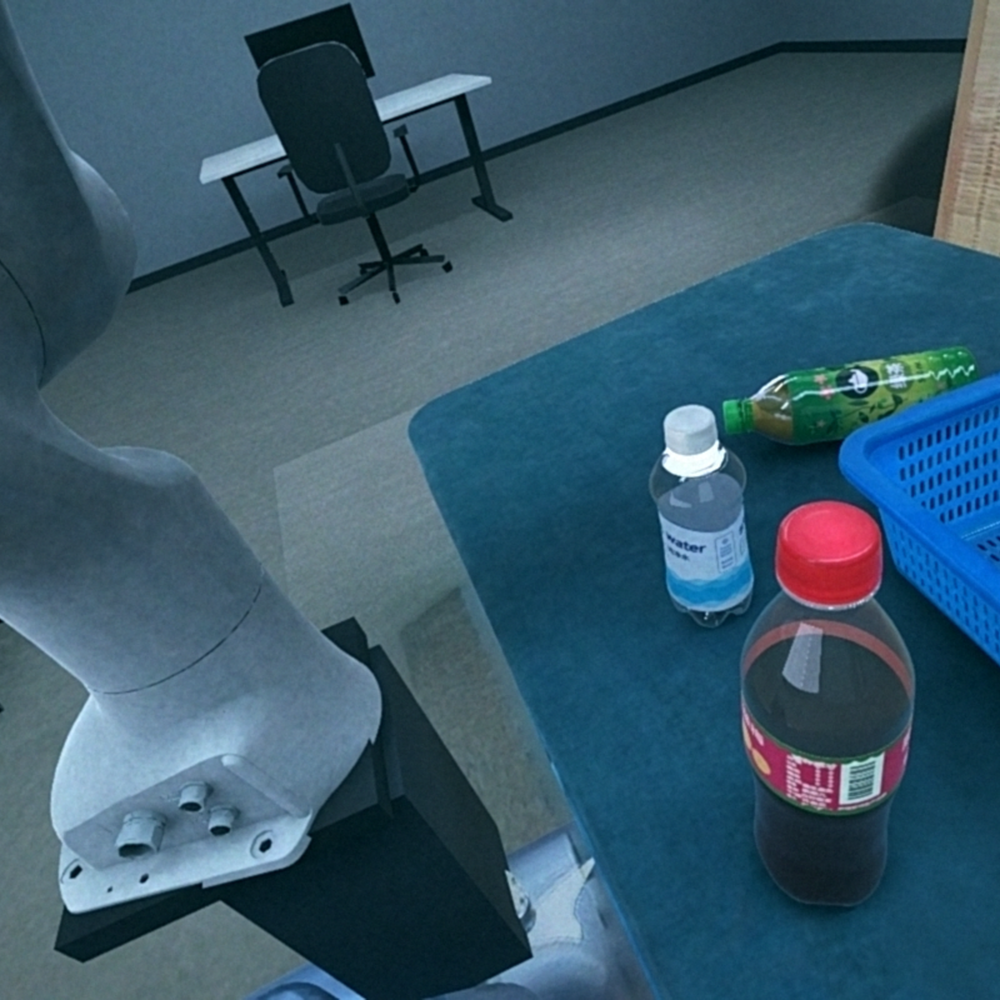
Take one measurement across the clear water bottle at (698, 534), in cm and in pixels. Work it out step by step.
Physical size ≈ 5.3 cm
Endpoints: (664, 540), (744, 528)
Size in the image = √((744 - 664)² + (540 - 528)²) = 81 px
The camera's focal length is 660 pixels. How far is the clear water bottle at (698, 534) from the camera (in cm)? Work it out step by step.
Distance from the camera = focal length × physical size / size in the image = 660 × 5.3 / 81 = 43.2 cm
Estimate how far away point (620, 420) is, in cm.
71.0
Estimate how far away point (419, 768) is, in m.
0.511
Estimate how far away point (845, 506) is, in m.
0.211
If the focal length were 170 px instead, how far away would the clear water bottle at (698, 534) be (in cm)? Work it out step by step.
Distance from the camera = focal length × physical size / size in the image = 170 × 5.3 / 81 = 11.1 cm
